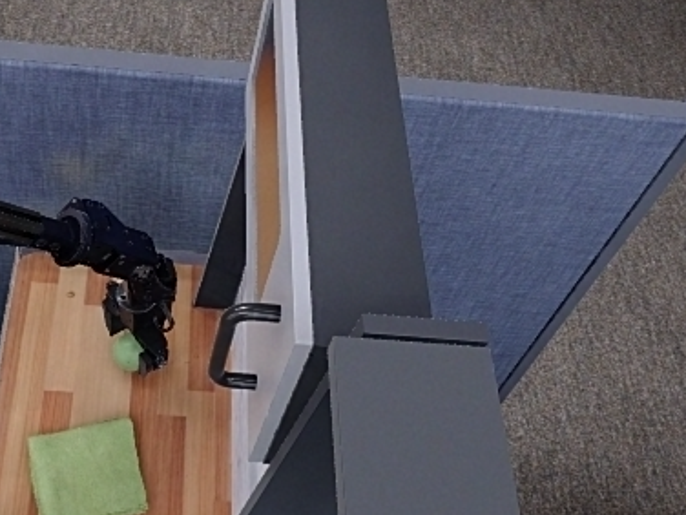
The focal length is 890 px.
- How far back from the door near (278, 291) is the green towel near (104, 479) along the optical axis?
- 36.4 centimetres
- how far is the green towel near (104, 479) from the door near (278, 291) in real life
- 46.0 centimetres
- am i right that the surface at (451, 395) is further from camera than the surface at (274, 285)
(yes/no)
- No
- Estimate the real-world distance between the surface at (245, 22) and the surface at (451, 395).
- 182.6 centimetres
- Please identify which of the surface at (228, 417) and the surface at (666, 57) is nearest the camera.
- The surface at (228, 417)
- Report the depth value at the surface at (33, 439).
- 85.0 centimetres
